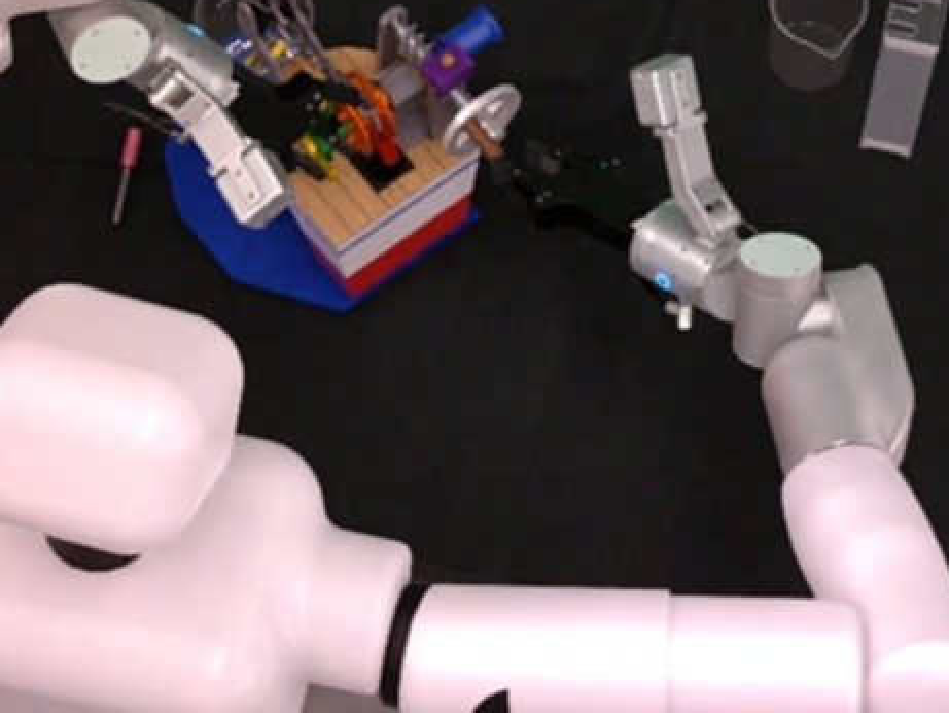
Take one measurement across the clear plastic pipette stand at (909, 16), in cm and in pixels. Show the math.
Real size ≈ 4.2 cm
Opposite edges: (889, 12), (942, 23)
Size in the image = √((942 - 889)² + (23 - 12)²) = 54 px
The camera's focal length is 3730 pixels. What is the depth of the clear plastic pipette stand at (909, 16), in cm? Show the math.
Depth = focal length × real size / size in the image = 3730 × 4.2 / 54 = 290.1 cm
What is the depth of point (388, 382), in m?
2.954
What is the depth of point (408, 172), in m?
2.898
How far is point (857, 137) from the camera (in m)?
3.067
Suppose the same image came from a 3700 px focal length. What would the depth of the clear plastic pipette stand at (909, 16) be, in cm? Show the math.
Depth = focal length × real size / size in the image = 3700 × 4.2 / 54 = 287.8 cm
